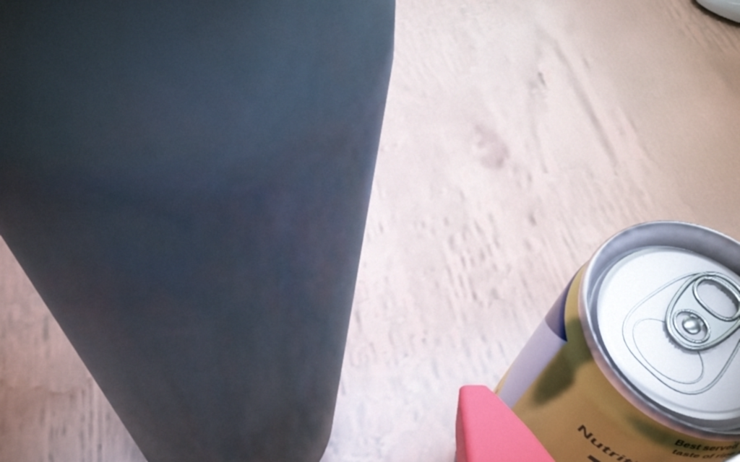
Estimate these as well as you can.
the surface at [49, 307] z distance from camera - 0.14 m
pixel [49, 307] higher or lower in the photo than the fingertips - higher
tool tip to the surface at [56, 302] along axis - 0.01 m
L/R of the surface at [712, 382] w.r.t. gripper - right
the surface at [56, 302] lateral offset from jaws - left by 0.06 m
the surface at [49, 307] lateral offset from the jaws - left by 0.06 m
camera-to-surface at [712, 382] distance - 0.15 m
